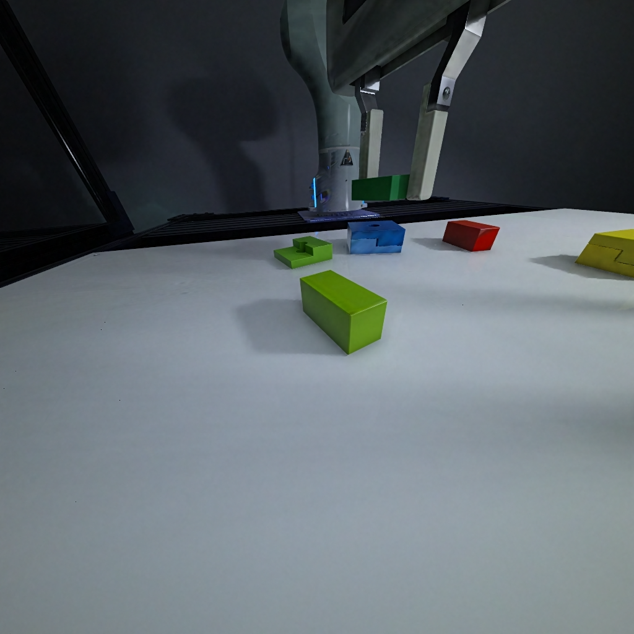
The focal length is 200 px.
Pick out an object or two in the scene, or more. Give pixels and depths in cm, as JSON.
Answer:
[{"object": "yellow block", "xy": [611, 238], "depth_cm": 18.9}, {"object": "blue square block", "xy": [383, 235], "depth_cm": 26.0}, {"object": "light green block", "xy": [306, 249], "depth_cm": 25.8}, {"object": "dark green square block", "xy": [379, 188], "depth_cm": 19.7}, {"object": "red block", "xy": [477, 241], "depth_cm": 25.4}]

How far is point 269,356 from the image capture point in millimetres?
122

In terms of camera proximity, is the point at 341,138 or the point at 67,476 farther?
the point at 341,138

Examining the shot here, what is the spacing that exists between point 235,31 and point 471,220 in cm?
109.1

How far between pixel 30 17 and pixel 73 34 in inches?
4.14

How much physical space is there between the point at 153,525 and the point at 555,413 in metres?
0.16

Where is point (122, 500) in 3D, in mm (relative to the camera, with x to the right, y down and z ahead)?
(-67, 63, 68)

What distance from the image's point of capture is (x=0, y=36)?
0.50m

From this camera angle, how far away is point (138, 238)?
1.621ft

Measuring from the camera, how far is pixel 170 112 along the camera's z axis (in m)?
0.80

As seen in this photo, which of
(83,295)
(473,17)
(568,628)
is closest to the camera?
(568,628)

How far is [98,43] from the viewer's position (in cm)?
68.5

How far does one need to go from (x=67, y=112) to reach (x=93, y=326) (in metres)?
0.98

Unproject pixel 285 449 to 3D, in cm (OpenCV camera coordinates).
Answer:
(-1.3, 5.3, 7.9)

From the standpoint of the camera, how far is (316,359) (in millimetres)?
118

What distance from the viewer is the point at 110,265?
289mm

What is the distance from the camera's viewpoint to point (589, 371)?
0.10 meters

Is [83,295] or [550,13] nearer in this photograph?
[83,295]
